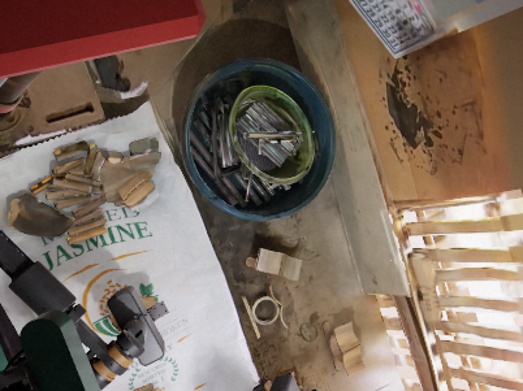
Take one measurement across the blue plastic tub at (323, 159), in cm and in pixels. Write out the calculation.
Real size ≈ 36.1 cm
Edges: (258, 57), (258, 220)
Size in pixels = 220 - 57 = 163 px
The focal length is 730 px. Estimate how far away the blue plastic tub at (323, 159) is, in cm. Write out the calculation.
Distance = focal length * real size / size in pixels = 730 * 36.1 / 163 = 161.7 cm
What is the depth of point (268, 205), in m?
1.722
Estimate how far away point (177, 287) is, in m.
1.594
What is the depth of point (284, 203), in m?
1.712
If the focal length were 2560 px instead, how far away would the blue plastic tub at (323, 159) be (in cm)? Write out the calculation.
Distance = focal length * real size / size in pixels = 2560 * 36.1 / 163 = 567.0 cm
